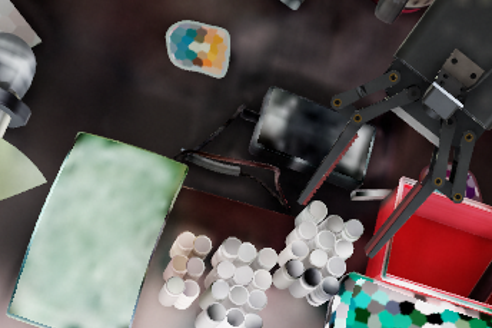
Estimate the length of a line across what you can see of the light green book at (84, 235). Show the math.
Real size ≈ 8.9 cm
Endpoints: (38, 219), (151, 259)
Apparent size = √((151 − 38)² + (259 − 219)²) = 120 px
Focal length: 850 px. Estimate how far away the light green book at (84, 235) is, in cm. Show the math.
Depth = focal length × real size / apparent size = 850 × 8.9 / 120 = 63.0 cm
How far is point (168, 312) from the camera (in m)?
0.665
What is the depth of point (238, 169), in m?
0.739
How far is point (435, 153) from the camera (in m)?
0.682
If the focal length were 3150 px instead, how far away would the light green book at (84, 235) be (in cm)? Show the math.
Depth = focal length × real size / apparent size = 3150 × 8.9 / 120 = 233.6 cm
